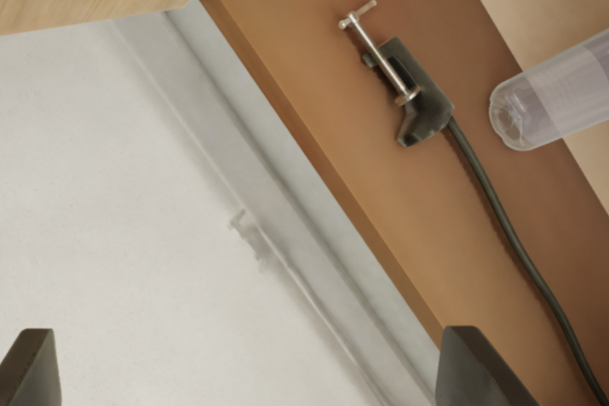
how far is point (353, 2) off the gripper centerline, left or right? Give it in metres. With respect to the gripper tips, the lateral displacement of point (353, 2) is 0.103 metres to the right.
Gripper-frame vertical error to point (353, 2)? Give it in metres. The up/down move of the end effector in its own frame that lines it up with point (353, 2) is 0.087 metres up.
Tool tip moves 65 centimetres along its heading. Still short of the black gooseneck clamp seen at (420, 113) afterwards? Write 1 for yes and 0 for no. 0
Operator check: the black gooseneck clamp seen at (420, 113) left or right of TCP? Relative to the gripper, the black gooseneck clamp seen at (420, 113) is on the right.
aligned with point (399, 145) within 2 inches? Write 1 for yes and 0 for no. 0
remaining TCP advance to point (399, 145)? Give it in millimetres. The along-axis distance from the fingertips to point (399, 145) works out to 362 millimetres.
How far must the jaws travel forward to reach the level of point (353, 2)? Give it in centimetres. Along where the gripper points, the separation between its tips and point (353, 2) is 41.9 centimetres.
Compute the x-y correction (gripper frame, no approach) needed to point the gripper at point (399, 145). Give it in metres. To line the gripper up with point (399, 145) in its own frame, it should move 0.138 metres to the right and 0.024 metres down.
